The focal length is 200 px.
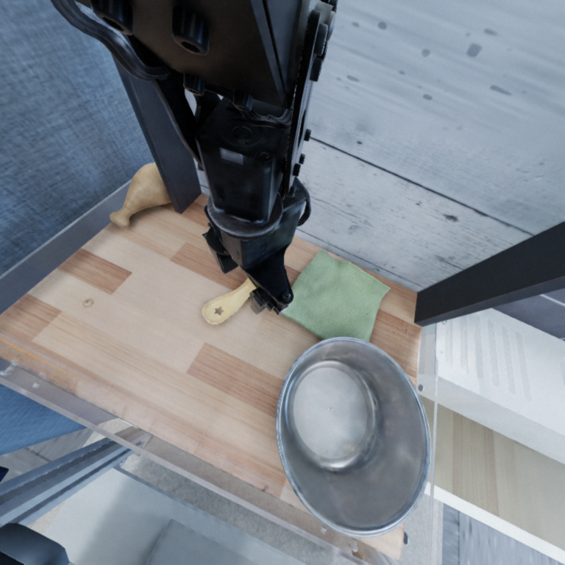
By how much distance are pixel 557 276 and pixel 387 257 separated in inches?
4.71

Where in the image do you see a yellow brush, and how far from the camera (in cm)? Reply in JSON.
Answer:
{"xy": [236, 301], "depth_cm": 21.2}

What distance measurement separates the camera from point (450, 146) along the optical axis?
130 mm

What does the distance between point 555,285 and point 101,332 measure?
14.10 inches

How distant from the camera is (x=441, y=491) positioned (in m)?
0.234

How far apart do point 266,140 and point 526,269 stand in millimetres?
207

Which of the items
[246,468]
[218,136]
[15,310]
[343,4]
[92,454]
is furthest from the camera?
[92,454]

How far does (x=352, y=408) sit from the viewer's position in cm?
18.7

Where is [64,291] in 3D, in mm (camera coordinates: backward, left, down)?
(-191, 214, 9)

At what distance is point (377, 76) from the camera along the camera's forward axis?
0.118m

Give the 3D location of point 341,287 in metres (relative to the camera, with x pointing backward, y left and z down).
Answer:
(-0.235, -0.071, 0.006)

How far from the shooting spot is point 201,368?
18.2 centimetres

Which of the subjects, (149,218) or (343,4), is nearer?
(343,4)

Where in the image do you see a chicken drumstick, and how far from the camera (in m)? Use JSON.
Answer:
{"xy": [140, 190], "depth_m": 0.221}

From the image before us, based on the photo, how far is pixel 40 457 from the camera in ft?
1.621

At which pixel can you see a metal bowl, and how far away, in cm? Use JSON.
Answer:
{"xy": [377, 441], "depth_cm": 17.4}

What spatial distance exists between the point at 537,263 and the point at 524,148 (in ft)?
0.265

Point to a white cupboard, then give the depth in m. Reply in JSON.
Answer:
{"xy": [473, 512], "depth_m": 0.230}

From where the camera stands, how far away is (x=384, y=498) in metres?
0.138

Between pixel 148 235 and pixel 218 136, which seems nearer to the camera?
pixel 218 136

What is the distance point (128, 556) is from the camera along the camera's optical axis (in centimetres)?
33.1
